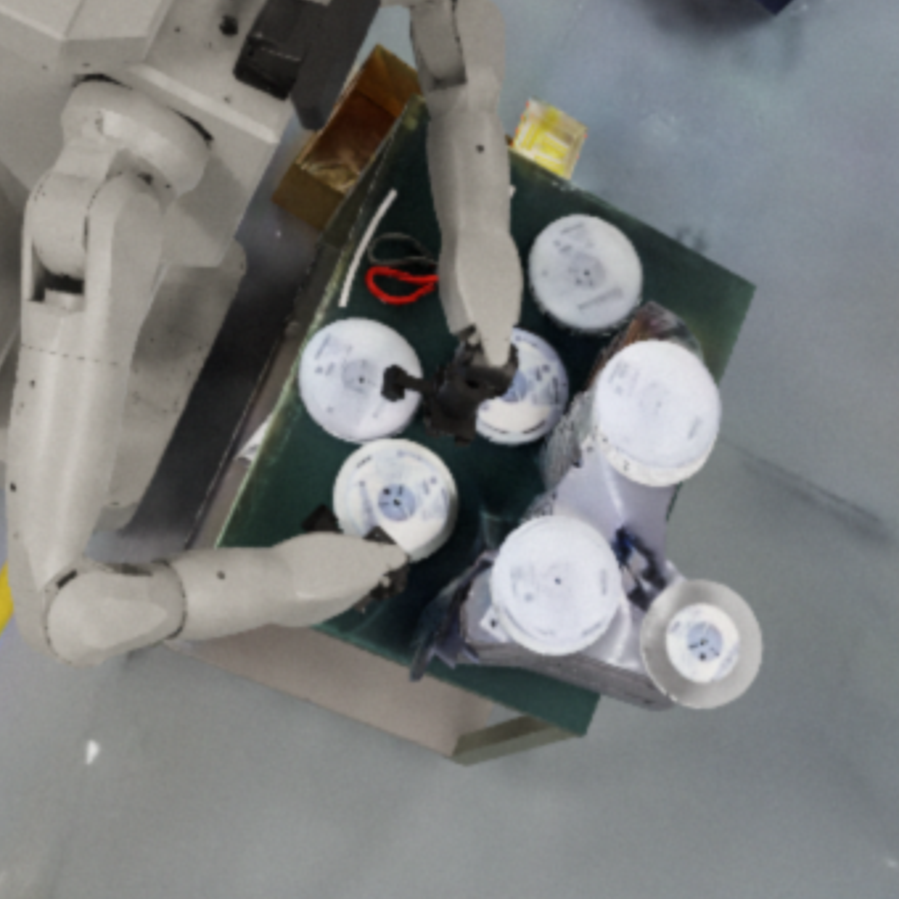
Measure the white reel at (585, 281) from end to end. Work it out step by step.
Physical size ≈ 17.7 cm
Edges: (585, 216), (585, 332)
Size in pixels = 332 − 216 = 116 px
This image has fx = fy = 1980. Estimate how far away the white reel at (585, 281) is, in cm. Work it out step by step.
Distance from the camera = focal length × physical size ÷ size in pixels = 1980 × 17.7 ÷ 116 = 302.1 cm
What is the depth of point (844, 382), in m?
3.910
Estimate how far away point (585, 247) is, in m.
2.931
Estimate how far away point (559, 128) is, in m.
3.020
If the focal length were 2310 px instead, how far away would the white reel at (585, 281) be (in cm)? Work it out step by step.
Distance from the camera = focal length × physical size ÷ size in pixels = 2310 × 17.7 ÷ 116 = 352.5 cm
